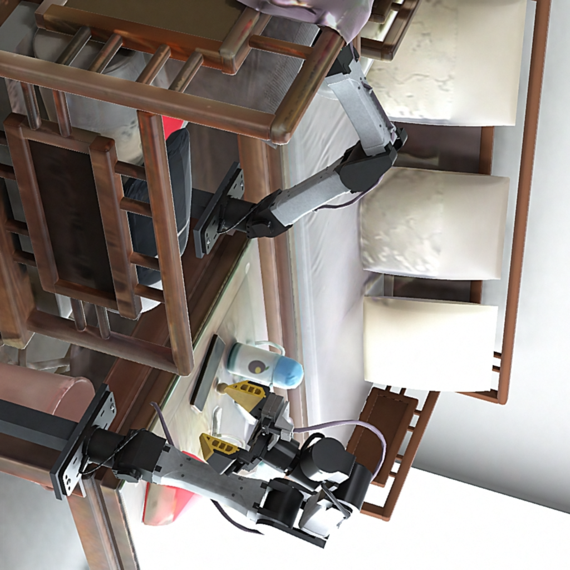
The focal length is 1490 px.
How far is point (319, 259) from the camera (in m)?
4.087
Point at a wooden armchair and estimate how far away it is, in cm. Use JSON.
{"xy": [51, 176], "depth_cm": 224.0}
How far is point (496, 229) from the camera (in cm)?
434.2
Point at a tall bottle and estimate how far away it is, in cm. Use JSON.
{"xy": [255, 364], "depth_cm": 324.7}
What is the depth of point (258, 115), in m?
1.986
